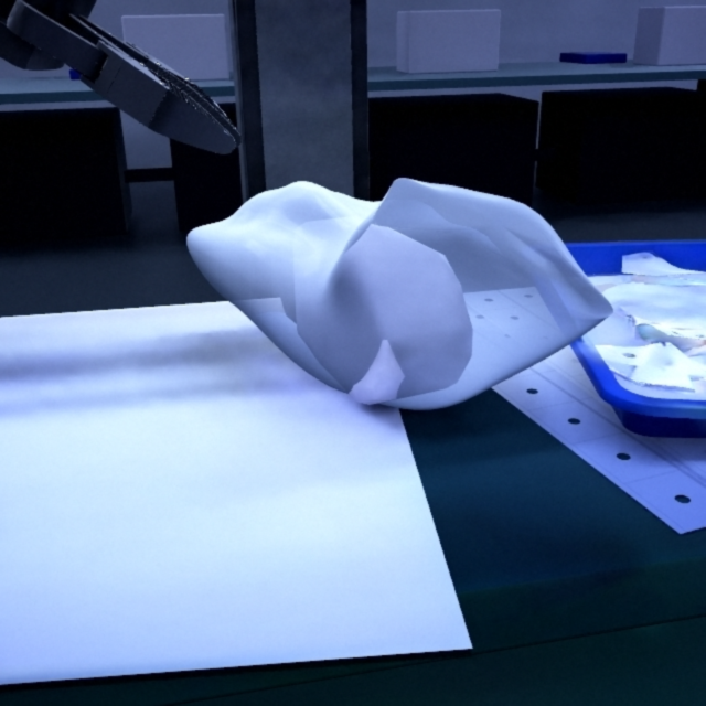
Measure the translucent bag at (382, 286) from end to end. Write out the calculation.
Real span: about 19.0 cm
Edges: (275, 345), (528, 207)
Span in the image = sqrt((528 - 275)^2 + (345 - 207)^2) = 288 px
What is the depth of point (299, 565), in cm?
37.5
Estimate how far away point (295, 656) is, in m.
0.321
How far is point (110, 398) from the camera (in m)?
0.546
